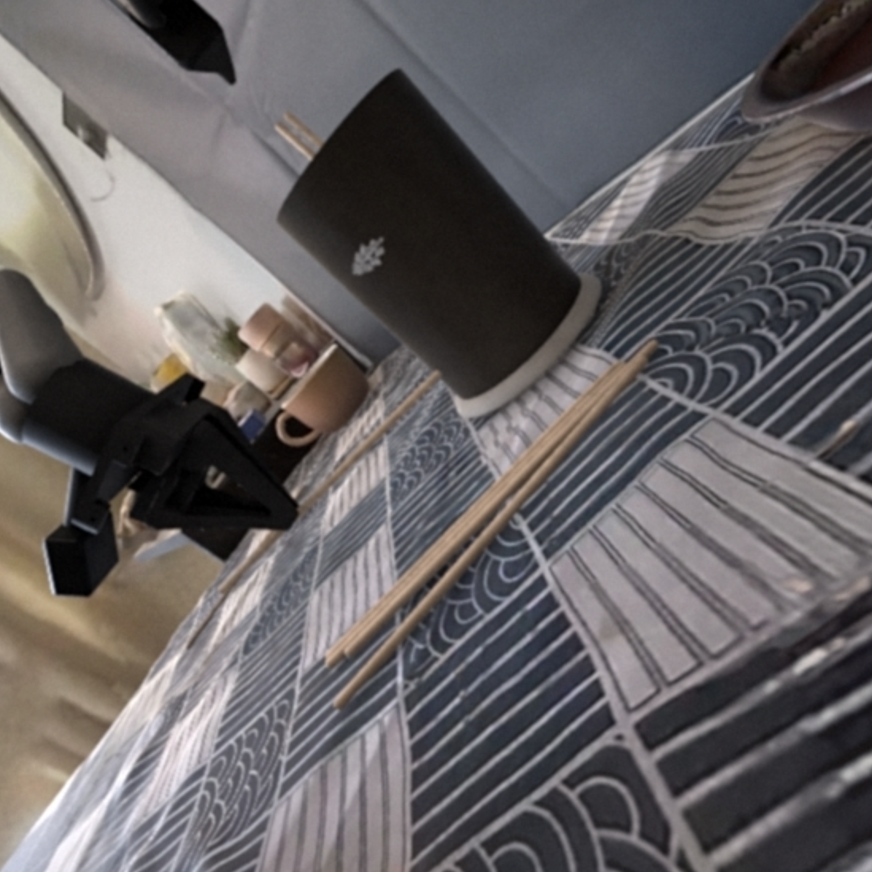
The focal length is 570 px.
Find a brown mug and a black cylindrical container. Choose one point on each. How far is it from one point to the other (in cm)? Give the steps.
Brown mug: at (332, 394), depth ≈ 67.8 cm
Black cylindrical container: at (442, 212), depth ≈ 29.8 cm
Offset in the image plane ≈ 13.0 cm
Depth offset = 67.8 - 29.8 = 38.0 cm
Straight-line distance = √(offset in the image plane² + depth offset²) = √(13.0² + 38.0²) = 40.2 cm
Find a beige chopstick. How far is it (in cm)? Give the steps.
Position in the image: (351, 458)
Edges: (298, 513), (439, 372)
Apparent span = √((439 - 298)² + (513 - 372)²) = 199 px
Real span ≈ 12.0 cm
Depth = focal length × real span / apparent span = 570 × 12.0 / 199 = 34.4 cm
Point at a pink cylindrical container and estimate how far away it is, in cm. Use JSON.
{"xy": [277, 331], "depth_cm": 80.8}
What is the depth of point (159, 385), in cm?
108.0
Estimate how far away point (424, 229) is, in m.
0.299
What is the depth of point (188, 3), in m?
0.202
